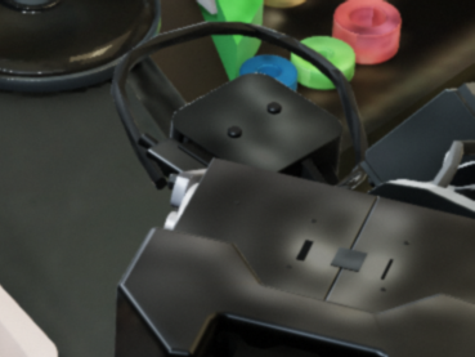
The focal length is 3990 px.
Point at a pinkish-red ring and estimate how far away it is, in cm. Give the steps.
Pixel: (362, 31)
Edges: (332, 32), (400, 32)
Apparent span = 400 - 332 = 68 px
Actual span ≈ 3.7 cm
Depth = focal length × actual span / apparent span = 3990 × 3.7 / 68 = 217.1 cm
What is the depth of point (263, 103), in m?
1.39
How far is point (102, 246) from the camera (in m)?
1.76
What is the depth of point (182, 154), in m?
1.37
